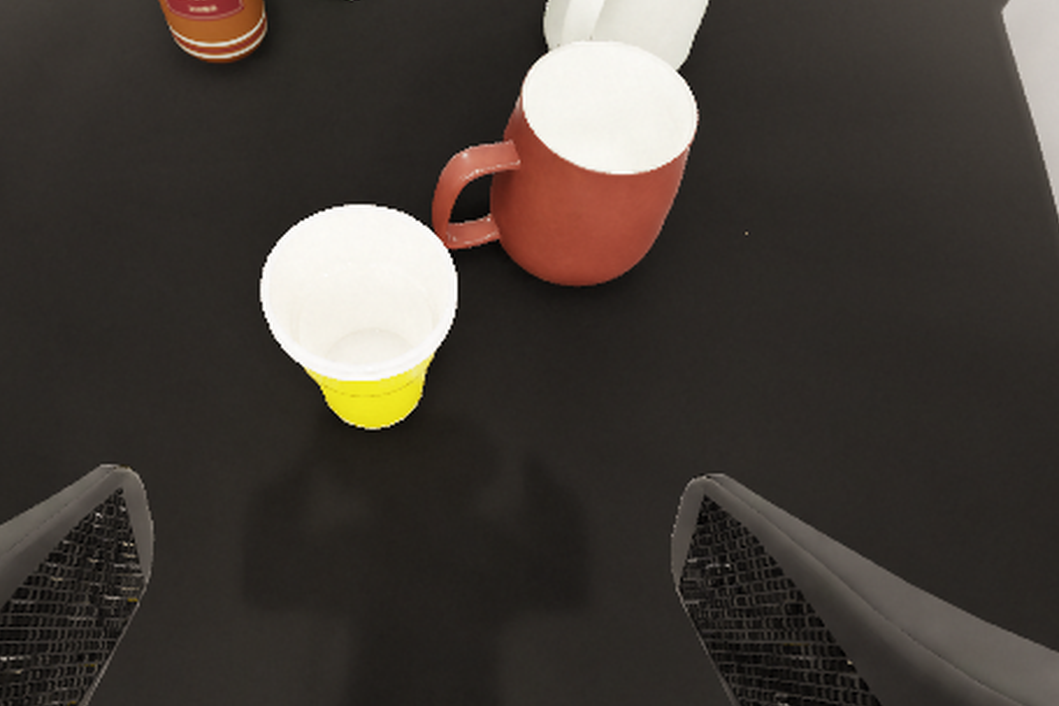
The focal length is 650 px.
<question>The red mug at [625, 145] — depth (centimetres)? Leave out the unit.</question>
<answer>35.1</answer>
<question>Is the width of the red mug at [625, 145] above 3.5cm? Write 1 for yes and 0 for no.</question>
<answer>1</answer>
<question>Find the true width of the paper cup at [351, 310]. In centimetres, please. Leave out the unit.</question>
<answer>7.4</answer>
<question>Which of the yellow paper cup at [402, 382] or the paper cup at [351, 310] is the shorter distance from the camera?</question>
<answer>yellow paper cup</answer>
